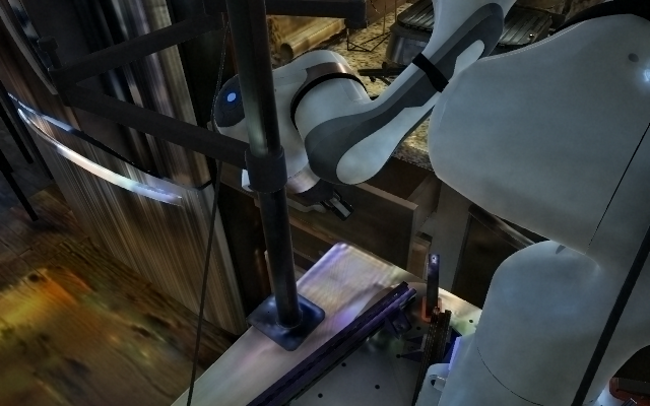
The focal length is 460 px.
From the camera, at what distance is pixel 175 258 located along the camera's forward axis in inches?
54.22

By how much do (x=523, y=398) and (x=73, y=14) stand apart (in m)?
1.016

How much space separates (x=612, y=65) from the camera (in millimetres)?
262

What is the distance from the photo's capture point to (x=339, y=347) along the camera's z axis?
0.578 metres

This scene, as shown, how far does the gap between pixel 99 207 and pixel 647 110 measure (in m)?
1.593

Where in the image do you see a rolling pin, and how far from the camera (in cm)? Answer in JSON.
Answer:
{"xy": [314, 37], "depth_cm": 104.7}

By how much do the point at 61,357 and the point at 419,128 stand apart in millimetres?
1419

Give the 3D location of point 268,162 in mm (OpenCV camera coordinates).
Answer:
(-54, -38, 444)

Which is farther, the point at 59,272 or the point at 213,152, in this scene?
the point at 59,272

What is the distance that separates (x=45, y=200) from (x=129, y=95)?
1.476m

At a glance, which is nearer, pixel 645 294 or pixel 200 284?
pixel 645 294

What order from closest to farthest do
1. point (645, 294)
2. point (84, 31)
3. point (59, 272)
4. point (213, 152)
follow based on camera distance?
point (645, 294), point (213, 152), point (84, 31), point (59, 272)

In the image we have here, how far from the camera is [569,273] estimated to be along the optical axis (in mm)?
334

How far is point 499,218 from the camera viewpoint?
824 millimetres

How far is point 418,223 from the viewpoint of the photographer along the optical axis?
0.880 metres

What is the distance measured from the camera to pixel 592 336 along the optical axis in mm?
298

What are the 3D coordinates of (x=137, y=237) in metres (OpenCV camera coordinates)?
(-0.597, 0.108, 1.475)

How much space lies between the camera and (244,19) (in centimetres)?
36.0
